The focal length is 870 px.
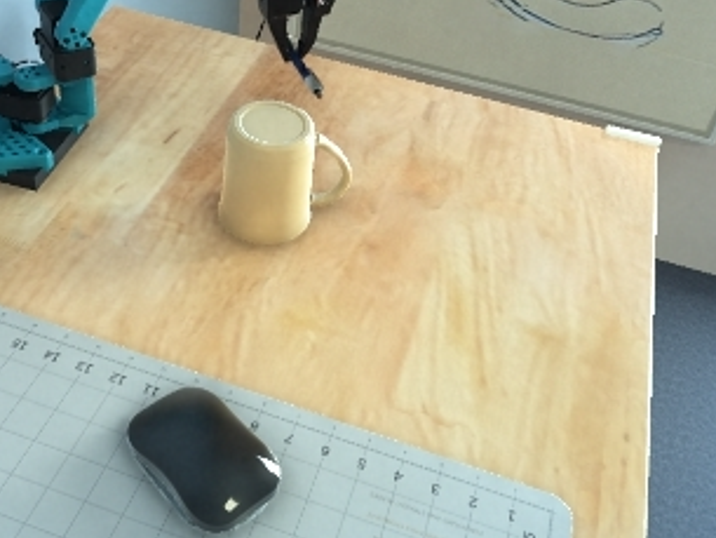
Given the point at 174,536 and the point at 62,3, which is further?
the point at 62,3

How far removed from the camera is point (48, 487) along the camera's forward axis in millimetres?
543

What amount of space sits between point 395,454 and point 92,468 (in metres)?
0.20

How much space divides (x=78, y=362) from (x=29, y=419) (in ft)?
0.17

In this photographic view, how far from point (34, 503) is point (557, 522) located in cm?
32.9

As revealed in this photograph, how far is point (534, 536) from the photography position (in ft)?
1.86

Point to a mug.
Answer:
(257,167)

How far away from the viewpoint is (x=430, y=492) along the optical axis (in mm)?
579

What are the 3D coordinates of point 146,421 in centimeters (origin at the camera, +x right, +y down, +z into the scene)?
(-13.5, 9.7, 55.9)

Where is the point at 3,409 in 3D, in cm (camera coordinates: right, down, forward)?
(-23.4, 9.2, 57.5)

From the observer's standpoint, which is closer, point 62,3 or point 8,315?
point 8,315

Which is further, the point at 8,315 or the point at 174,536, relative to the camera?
the point at 8,315

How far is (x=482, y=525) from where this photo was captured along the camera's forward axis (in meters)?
0.57

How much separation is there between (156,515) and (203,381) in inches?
4.06

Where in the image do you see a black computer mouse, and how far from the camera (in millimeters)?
[221, 485], 525 millimeters

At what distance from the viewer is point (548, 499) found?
58.9cm

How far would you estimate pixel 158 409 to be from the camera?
0.57 meters

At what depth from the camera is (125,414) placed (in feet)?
1.92

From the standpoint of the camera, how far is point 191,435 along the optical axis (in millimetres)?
541
